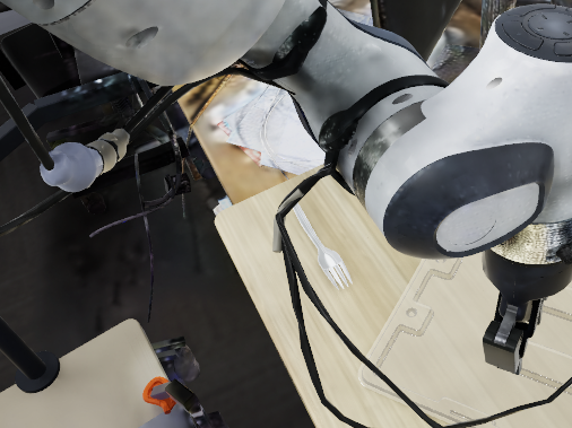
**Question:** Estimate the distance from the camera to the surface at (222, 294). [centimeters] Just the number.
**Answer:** 198.0

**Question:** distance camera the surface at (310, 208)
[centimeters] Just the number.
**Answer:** 89.0

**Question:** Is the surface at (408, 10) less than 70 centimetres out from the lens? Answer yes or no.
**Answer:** No.

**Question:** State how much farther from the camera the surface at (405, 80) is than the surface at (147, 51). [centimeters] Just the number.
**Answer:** 17.1

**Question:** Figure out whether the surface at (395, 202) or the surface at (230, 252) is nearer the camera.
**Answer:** surface at (395, 202)

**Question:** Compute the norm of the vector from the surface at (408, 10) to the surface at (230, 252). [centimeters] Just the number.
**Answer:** 38.4

